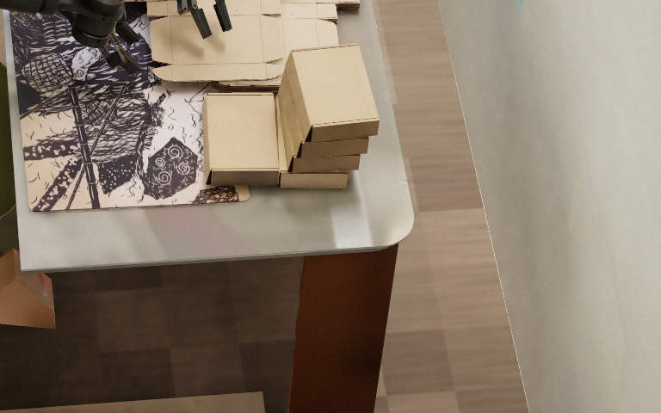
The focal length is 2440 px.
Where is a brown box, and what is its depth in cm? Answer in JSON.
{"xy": [341, 75], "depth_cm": 434.4}
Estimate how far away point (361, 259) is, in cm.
439.2
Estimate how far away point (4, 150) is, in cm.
486.7
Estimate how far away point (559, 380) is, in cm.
470.2
